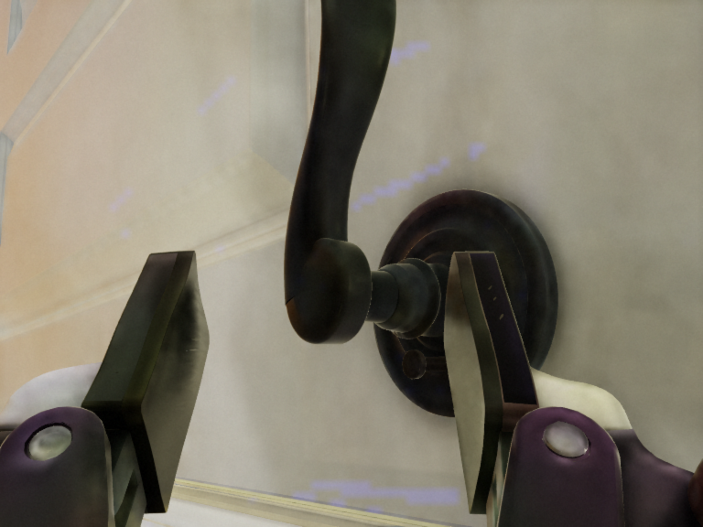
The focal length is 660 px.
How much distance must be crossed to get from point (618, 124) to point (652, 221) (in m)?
0.026

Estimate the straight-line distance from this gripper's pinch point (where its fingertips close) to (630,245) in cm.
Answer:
7.8

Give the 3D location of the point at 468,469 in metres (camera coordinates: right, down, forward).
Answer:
(0.017, 0.030, 0.096)

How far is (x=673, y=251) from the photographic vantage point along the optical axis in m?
0.145

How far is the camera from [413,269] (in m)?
0.172

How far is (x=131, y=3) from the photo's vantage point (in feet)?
1.477

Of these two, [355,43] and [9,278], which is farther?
[9,278]

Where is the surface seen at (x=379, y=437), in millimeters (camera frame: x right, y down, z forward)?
(9, 57, 212)

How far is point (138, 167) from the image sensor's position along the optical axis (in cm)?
40.7

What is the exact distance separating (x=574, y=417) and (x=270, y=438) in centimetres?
20.1

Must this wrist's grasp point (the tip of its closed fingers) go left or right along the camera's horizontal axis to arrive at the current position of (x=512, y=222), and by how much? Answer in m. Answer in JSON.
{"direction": "right", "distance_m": 0.047}

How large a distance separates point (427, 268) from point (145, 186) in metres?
0.269

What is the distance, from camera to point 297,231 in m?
0.164

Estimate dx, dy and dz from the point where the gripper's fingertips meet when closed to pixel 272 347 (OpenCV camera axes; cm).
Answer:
(-2.7, 2.8, 14.8)

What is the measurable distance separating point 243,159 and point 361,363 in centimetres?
12.8

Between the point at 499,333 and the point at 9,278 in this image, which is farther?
the point at 9,278

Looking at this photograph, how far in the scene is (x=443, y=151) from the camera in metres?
0.203

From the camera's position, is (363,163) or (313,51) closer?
(363,163)

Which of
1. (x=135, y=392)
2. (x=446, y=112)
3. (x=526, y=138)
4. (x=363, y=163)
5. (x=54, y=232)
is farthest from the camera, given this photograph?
(x=54, y=232)

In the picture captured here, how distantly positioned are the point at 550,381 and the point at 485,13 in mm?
139

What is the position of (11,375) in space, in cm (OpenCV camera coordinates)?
(-31.4, 10.4, 60.5)

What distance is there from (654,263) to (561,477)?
0.309 ft

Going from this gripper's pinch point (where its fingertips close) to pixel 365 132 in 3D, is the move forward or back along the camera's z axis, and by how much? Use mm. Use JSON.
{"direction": "forward", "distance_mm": 45}

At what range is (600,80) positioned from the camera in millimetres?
163

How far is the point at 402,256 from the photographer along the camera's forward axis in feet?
0.666

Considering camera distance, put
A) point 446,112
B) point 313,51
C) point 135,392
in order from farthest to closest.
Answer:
point 313,51
point 446,112
point 135,392

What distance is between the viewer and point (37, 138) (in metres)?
0.625
